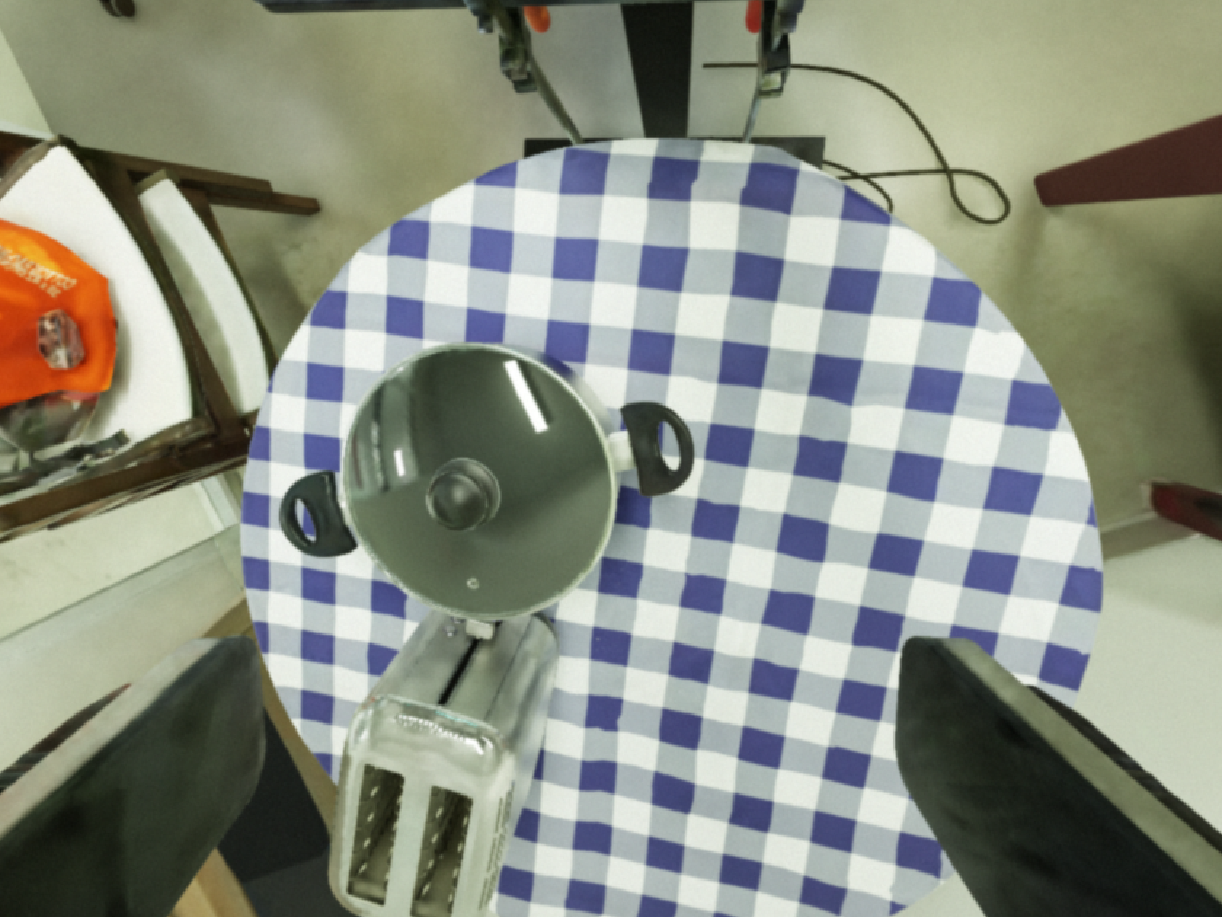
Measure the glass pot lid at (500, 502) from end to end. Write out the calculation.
Actual size ~ 24.7 cm
Edges: (376, 379), (580, 582)
Size in pixels = sqrt((580 - 376)**2 + (582 - 379)**2) = 288 px
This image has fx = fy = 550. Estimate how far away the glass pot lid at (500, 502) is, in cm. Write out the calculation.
Depth = focal length * actual size / size in pixels = 550 * 24.7 / 288 = 47.2 cm
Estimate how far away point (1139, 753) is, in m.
0.749
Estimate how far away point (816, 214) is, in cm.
50.1
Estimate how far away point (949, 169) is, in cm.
111.3
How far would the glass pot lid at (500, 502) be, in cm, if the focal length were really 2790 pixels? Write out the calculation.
Depth = focal length * actual size / size in pixels = 2790 * 24.7 / 288 = 239.3 cm
